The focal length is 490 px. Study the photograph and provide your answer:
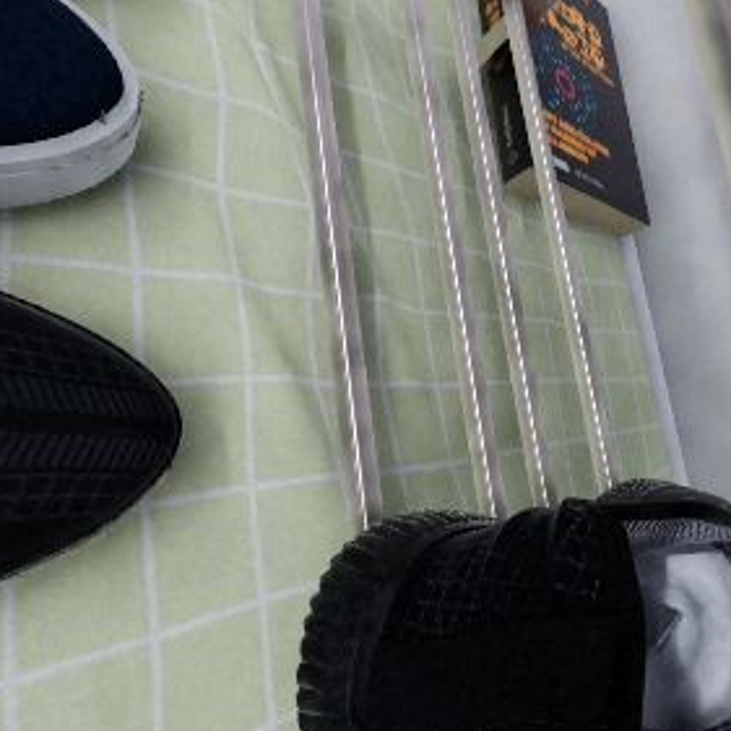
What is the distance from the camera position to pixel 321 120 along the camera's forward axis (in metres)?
0.20

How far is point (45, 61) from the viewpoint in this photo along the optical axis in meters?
0.18

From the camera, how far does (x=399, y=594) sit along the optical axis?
131 millimetres

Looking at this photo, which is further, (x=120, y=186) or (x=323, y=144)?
(x=120, y=186)

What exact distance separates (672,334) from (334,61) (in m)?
0.38

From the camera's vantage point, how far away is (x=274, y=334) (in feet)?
0.80

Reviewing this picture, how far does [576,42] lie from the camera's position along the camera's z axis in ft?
1.39

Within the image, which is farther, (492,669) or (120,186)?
(120,186)

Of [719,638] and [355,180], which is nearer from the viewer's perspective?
[719,638]

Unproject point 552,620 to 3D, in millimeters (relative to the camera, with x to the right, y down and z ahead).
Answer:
(41, 55, 97)

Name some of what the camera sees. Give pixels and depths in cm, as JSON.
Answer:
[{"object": "black sneaker", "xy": [646, 591], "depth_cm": 15.4}]

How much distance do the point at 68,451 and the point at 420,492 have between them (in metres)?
0.16

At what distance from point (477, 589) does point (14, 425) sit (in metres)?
0.13

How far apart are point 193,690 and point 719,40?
247 millimetres

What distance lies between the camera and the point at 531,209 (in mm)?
381

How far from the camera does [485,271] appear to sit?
334mm

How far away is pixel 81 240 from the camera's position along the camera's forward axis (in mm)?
219

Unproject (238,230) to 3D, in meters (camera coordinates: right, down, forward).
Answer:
(-0.053, -0.064, 0.251)
